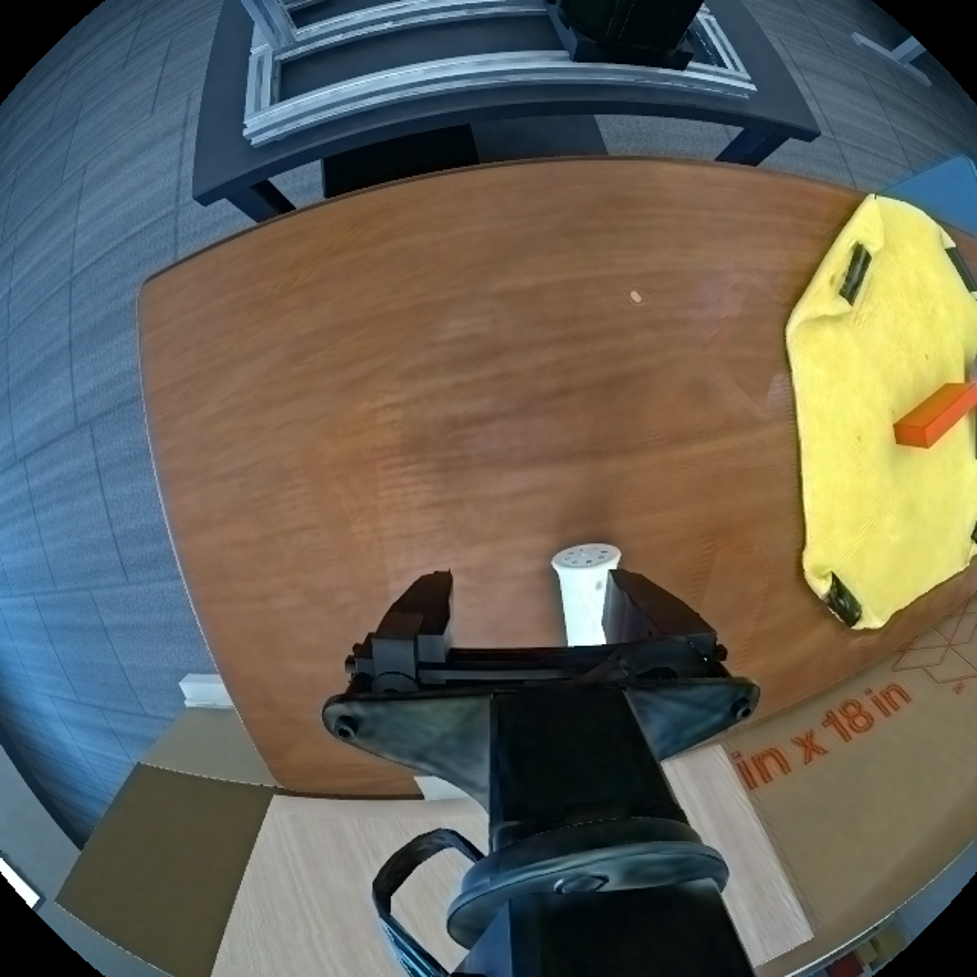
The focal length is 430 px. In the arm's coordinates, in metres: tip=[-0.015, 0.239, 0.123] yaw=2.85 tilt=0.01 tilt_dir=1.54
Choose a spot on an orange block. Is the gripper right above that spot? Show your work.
Orange block: pixel (939, 408)
Spot straight below the gripper: (519, 557)
Offset right in the image ≈ 0.264 m
Offset up in the image ≈ 0.087 m
Image right, in the arm's axes = (cos(yaw), sin(yaw)) = (cos(2.85), sin(2.85)) = (-0.958, 0.287)
Image up, in the arm's axes = (-sin(yaw), cos(yaw)) = (-0.287, -0.958)
Move = offset right × image right + offset up × image up = 0.264 × (-0.958, 0.287) + 0.087 × (-0.287, -0.958) = (-0.278, -0.008) m
New position = tip + move = (-0.015, 0.239) + (-0.278, -0.008) = (-0.293, 0.231) m
Length of the move = √((-0.278)² + (-0.008)²) = 0.278 m
Lined up (within 0.02 m)? 0.278 ≥ 0.02, so no
